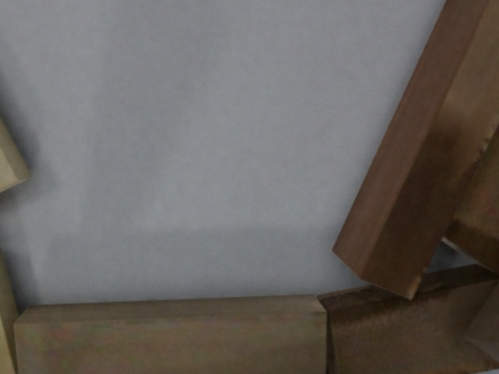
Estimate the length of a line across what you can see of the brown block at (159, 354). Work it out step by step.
True size: about 7.0 cm
Edges: (17, 360), (326, 348)
Size in pixels = sqrt((326 - 17)^2 + (360 - 348)^2) = 309 px
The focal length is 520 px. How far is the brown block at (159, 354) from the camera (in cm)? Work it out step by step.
Distance from the camera = focal length * true size / size in pixels = 520 * 7.0 / 309 = 11.8 cm
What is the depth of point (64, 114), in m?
0.117
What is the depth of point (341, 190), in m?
0.124
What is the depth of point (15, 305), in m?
0.125
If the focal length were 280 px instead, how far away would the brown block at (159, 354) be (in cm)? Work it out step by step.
Distance from the camera = focal length * true size / size in pixels = 280 * 7.0 / 309 = 6.3 cm
